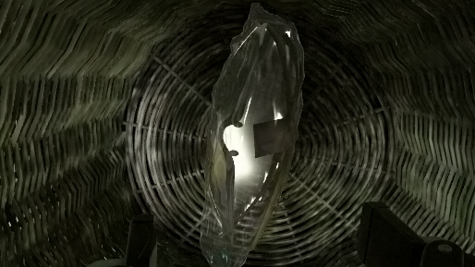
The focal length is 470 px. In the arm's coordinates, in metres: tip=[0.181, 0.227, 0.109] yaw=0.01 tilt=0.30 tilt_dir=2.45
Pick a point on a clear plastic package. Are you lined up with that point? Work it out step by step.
Clear plastic package: pixel (261, 63)
Spot straight below the gripper: (261, 178)
Error right in the picture ≈ 0.001 m
Error up in the picture ≈ 0.064 m
Picture right, in the arm's axes = (cos(yaw), sin(yaw)) = (cos(0.01), sin(0.01)) = (1.000, 0.010)
Picture up, in the arm's axes = (-sin(yaw), cos(yaw)) = (-0.010, 1.000)
Move = error right · picture right + error up · picture up = 0.001 · (1.000, 0.010) + 0.064 · (-0.010, 1.000) = (0.000, 0.064) m
Target = tip + move = (0.181, 0.227) + (0.000, 0.064) = (0.181, 0.291) m
Length of the move = √(0.000² + 0.064²) = 0.064 m
Lined up (within 0.02 m)? 0.064 ≥ 0.02, so no
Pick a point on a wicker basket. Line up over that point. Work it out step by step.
Wicker basket: pixel (418, 55)
Spot straight below the gripper: (261, 178)
Error right in the picture ≈ 0.084 m
Error up in the picture ≈ 0.066 m
Picture right, in the arm's axes = (cos(yaw), sin(yaw)) = (cos(0.01), sin(0.01)) = (1.000, 0.010)
Picture up, in the arm's axes = (-sin(yaw), cos(yaw)) = (-0.010, 1.000)
Move = error right · picture right + error up · picture up = 0.084 · (1.000, 0.010) + 0.066 · (-0.010, 1.000) = (0.083, 0.067) m
Target = tip + move = (0.181, 0.227) + (0.083, 0.067) = (0.264, 0.294) m
Length of the move = √(0.083² + 0.067²) = 0.107 m
Lined up before moving (within 0.02 m)? 0.107 ≥ 0.02, so no
